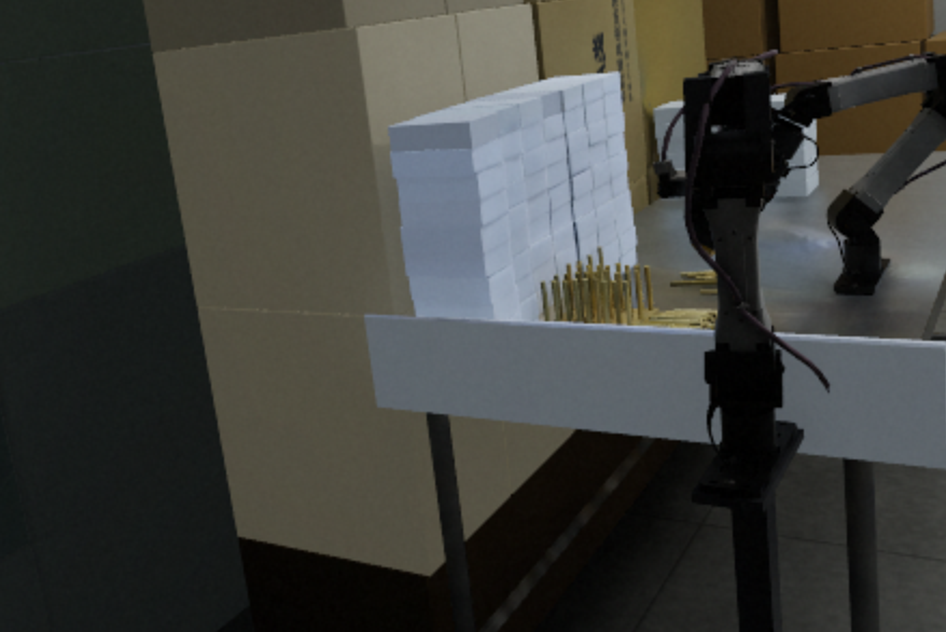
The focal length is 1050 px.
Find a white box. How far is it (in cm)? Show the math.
Position in the image: (451, 190)
Endpoints: (398, 193), (506, 180)
Size in the image = √((506 - 398)² + (193 - 180)²) = 109 px
Physical size ≈ 17.2 cm
Depth = focal length × physical size / size in the image = 1050 × 17.2 / 109 = 165.7 cm
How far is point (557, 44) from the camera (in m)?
2.295
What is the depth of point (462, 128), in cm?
158.5
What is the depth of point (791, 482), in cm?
275.1
